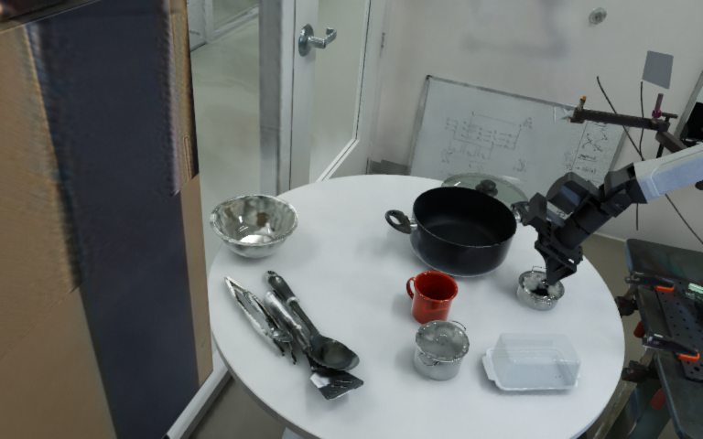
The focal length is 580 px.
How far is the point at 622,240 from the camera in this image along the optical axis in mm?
2765

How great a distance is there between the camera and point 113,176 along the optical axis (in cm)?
50.3

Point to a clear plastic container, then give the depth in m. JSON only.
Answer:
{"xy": [518, 362], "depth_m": 1.043}

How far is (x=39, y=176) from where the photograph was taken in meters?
0.426

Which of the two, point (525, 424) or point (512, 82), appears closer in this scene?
point (525, 424)

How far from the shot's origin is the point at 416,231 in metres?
1.342

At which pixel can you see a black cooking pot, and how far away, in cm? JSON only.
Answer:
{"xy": [440, 231], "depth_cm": 147.6}

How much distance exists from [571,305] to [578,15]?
4.891 feet

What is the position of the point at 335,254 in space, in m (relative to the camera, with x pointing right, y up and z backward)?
(-0.038, -0.083, -1.374)

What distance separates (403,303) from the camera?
1.260 metres

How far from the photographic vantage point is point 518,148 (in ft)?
8.793

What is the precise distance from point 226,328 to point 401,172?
6.448 ft

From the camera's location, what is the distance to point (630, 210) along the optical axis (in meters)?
2.682

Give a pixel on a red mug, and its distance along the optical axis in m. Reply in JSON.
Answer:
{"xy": [427, 305], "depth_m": 1.175}

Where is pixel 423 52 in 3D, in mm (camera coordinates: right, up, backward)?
(323, 751, -2626)

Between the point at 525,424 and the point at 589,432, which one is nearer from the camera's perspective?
the point at 525,424

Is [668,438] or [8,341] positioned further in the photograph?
[668,438]

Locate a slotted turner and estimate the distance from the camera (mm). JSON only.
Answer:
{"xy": [330, 374], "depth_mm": 1062}

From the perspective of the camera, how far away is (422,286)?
4.066ft

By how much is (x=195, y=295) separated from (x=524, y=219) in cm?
89.9

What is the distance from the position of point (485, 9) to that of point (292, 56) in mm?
1102

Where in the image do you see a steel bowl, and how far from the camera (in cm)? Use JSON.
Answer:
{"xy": [254, 212], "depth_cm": 142.0}
